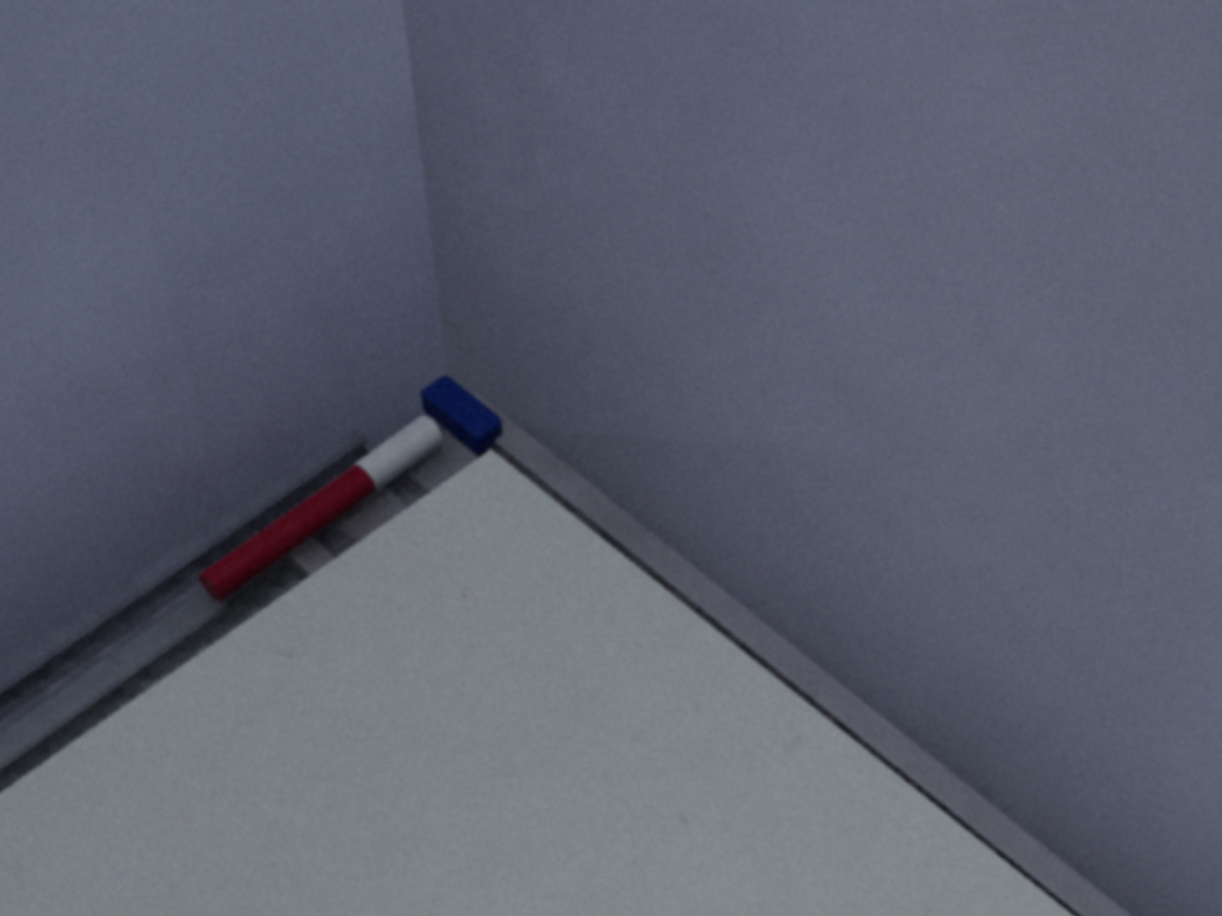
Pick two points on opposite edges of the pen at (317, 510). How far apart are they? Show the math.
Actual size: about 9.2 cm
Edge pixels: (206, 591), (436, 426)
Size in pixels = sqrt((436 - 206)^2 + (591 - 426)^2) = 283 px
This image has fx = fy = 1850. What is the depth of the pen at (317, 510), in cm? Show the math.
Depth = focal length * actual size / size in pixels = 1850 * 9.2 / 283 = 60.1 cm
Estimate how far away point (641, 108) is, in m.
0.50
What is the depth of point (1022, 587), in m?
0.51
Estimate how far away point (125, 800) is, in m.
0.53
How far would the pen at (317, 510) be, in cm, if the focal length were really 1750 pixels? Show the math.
Depth = focal length * actual size / size in pixels = 1750 * 9.2 / 283 = 56.9 cm
